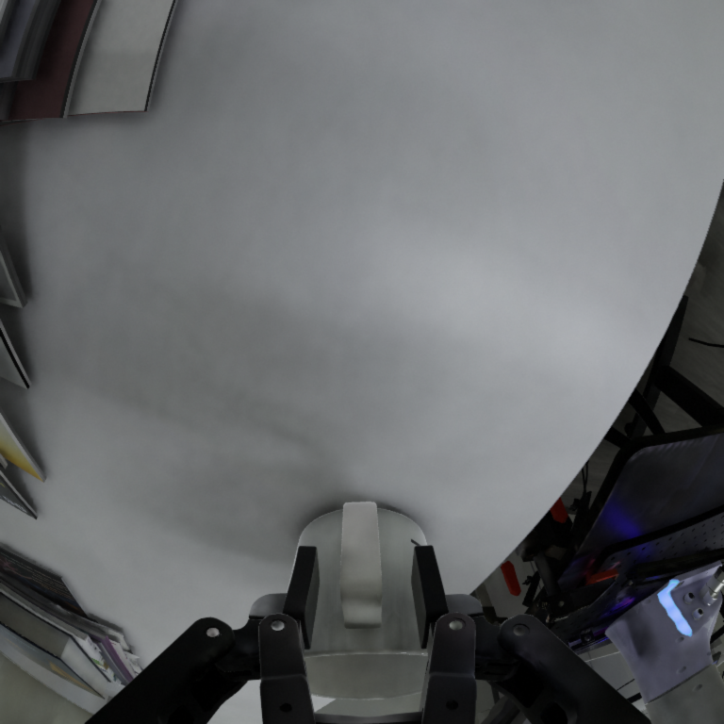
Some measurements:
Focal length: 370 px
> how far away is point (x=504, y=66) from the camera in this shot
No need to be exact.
4 in
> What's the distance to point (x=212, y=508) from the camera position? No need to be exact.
8 in
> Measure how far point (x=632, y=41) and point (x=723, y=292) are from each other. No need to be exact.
64 in
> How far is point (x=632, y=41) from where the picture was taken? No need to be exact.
4 in
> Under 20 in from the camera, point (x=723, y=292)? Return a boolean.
false
